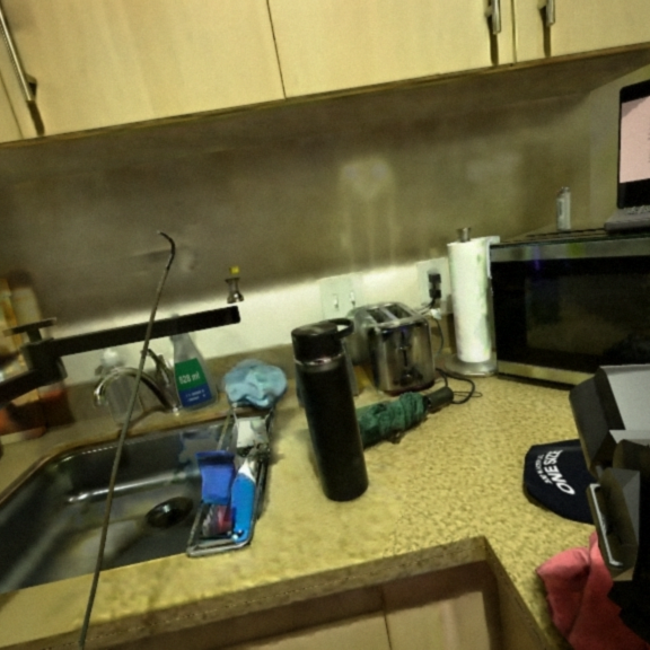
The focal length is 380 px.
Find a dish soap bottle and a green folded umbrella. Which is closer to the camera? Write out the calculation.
Dish soap bottle: at (191, 384), depth ≈ 94.6 cm
Green folded umbrella: at (395, 422), depth ≈ 68.5 cm
Compare the depths: 68.5 < 94.6
Closer: green folded umbrella
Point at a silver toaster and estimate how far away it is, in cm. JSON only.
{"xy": [384, 349], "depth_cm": 81.8}
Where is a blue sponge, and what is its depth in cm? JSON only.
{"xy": [216, 464], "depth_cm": 66.8}
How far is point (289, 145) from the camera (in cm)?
93.8
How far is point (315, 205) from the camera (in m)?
0.98
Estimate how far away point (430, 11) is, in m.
0.62
